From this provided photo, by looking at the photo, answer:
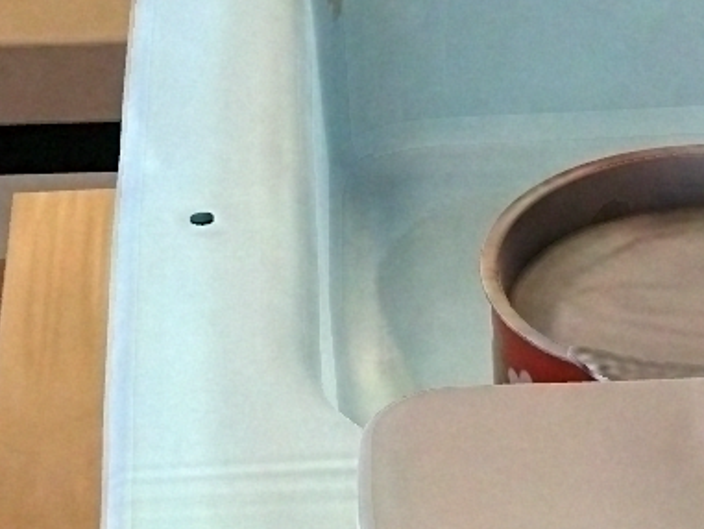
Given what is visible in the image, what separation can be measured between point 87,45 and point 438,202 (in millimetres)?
199

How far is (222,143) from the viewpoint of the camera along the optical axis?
1.779 ft

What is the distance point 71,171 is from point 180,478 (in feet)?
1.406

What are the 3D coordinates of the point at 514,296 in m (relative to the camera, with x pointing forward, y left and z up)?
(0.519, -0.023, -0.005)

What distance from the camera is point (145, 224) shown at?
52.2 cm

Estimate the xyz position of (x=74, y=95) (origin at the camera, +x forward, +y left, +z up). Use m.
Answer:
(0.822, 0.063, 0.039)

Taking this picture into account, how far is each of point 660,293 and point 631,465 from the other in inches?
3.07

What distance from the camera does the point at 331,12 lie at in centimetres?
61.9

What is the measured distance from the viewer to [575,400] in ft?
1.492

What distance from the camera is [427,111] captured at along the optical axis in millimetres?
644

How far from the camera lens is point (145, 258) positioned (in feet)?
1.687

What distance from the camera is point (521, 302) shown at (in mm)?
517

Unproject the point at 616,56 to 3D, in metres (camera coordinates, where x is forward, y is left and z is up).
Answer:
(0.638, -0.047, 0.037)

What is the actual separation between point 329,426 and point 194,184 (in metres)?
0.068

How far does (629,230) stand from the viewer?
534mm

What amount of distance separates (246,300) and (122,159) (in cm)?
4.9

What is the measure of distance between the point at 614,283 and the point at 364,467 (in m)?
0.087

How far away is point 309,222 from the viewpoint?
0.528m
